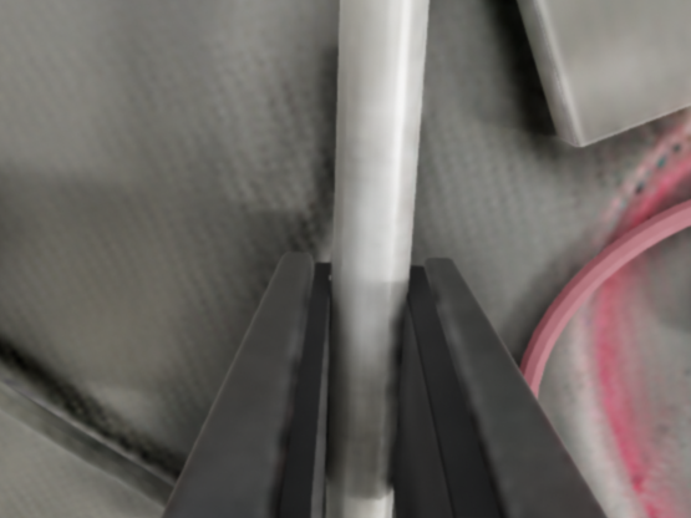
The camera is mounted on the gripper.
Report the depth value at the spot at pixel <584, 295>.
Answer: 9.9 centimetres
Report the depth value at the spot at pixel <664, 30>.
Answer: 8.3 centimetres
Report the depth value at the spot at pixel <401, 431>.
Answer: 8.2 centimetres
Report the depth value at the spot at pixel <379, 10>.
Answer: 6.8 centimetres
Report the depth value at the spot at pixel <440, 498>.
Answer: 5.0 centimetres
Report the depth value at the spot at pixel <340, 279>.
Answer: 8.0 centimetres
